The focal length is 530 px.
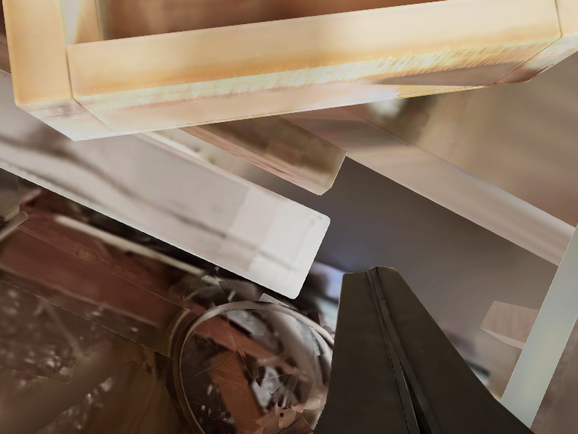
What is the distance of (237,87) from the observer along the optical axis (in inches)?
5.35

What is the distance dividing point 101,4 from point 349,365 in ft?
0.490

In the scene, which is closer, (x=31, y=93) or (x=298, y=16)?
(x=31, y=93)

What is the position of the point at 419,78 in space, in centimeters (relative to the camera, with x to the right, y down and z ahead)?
(3.8, -4.0, 15.3)

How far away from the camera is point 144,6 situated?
0.549 feet

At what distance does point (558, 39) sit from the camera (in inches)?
5.39

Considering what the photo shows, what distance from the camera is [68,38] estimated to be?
0.427ft

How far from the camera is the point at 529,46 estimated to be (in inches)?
5.43

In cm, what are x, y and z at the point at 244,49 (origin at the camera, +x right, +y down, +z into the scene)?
(-1.1, -4.1, 12.9)

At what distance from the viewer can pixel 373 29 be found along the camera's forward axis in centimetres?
13.1

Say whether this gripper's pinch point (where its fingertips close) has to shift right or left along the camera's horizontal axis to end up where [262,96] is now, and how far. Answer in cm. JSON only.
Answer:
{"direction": "left", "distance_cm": 2.1}

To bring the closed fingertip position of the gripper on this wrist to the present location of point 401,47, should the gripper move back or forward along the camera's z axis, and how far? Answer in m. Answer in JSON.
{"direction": "forward", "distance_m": 0.038}

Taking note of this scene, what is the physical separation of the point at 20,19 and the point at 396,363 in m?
0.118

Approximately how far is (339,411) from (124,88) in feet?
0.323

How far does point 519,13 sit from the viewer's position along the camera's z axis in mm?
134

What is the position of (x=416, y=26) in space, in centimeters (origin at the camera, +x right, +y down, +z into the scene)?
(3.2, -4.8, 13.2)

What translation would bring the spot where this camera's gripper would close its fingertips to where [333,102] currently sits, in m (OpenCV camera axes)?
(0.000, -0.049, 0.072)

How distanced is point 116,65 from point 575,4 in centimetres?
11.7

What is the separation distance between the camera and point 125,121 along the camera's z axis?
0.498 feet

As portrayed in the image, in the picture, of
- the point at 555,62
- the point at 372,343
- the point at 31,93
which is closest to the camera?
the point at 372,343

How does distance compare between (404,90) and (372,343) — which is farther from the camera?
(404,90)

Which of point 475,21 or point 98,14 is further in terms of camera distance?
point 98,14

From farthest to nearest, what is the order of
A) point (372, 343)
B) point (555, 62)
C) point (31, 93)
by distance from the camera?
point (555, 62) > point (31, 93) > point (372, 343)

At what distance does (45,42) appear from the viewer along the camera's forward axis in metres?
0.126

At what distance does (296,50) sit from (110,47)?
0.045 m

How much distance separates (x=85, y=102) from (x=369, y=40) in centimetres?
7.2

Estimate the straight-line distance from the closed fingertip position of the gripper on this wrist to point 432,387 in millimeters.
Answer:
35
